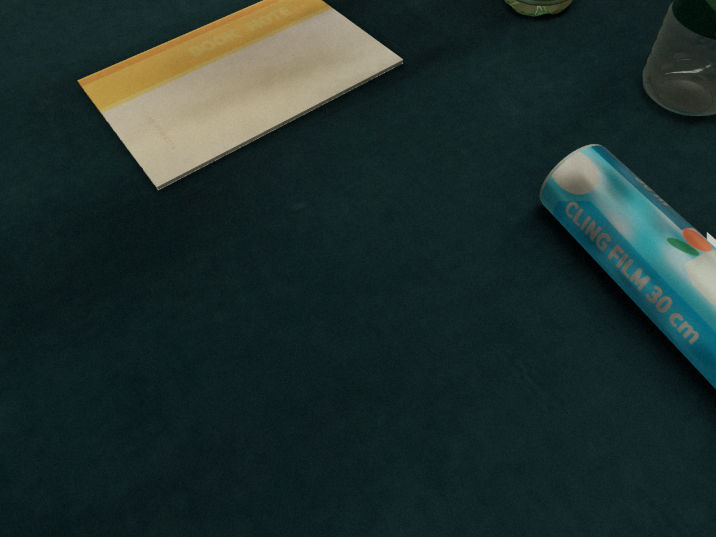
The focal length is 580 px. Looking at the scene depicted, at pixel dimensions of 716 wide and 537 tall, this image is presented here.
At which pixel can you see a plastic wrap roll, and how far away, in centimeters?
(614, 222), 30.3 centimeters

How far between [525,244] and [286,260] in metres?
0.145

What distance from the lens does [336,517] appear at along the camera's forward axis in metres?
0.266

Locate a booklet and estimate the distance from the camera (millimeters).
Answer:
[238, 97], 437 millimeters

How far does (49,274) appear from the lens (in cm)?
35.5

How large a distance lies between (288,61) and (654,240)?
0.305 m

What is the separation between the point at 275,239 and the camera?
1.186 ft

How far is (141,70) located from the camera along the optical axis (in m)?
0.462

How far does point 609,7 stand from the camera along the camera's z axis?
486 millimetres

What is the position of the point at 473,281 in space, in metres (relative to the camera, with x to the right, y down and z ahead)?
(0.067, 0.008, 0.336)

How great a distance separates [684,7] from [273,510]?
37.5 centimetres

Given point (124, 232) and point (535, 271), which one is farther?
point (124, 232)

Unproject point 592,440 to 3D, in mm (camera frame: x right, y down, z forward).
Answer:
(114, 83, 280)

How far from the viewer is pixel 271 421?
0.963 feet

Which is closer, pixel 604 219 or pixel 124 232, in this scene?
pixel 604 219

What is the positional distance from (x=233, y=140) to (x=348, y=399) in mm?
210

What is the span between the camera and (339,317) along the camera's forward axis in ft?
1.072

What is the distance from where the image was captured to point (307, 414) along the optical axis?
0.967 ft
